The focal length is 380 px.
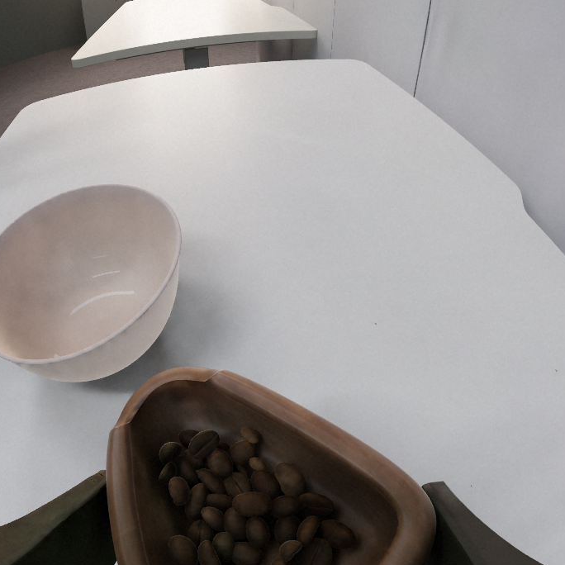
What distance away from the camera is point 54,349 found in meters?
0.229

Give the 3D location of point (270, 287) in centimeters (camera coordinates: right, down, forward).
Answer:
(-0.9, 0.3, 28.2)

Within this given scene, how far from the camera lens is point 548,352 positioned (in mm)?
236

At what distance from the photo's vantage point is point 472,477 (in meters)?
0.184

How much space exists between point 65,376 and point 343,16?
87.9 centimetres

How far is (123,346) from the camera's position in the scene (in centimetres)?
18.1

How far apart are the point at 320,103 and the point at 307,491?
0.522m

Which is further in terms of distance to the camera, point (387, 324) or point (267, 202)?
point (267, 202)

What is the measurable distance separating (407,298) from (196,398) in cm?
20.2

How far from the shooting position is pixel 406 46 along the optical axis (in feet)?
1.699

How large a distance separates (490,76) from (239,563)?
517 millimetres

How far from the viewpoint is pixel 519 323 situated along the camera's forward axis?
25.5 centimetres

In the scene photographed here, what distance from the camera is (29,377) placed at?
0.224 metres

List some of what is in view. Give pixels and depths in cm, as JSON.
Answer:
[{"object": "beige bowl", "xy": [107, 239], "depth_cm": 27.2}, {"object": "coffee beans", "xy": [330, 534], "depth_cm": 8.4}]

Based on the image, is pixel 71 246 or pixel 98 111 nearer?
pixel 71 246

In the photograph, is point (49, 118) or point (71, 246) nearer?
point (71, 246)

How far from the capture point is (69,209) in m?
0.250

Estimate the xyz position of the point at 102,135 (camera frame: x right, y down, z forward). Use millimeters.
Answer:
(-249, -194, 447)
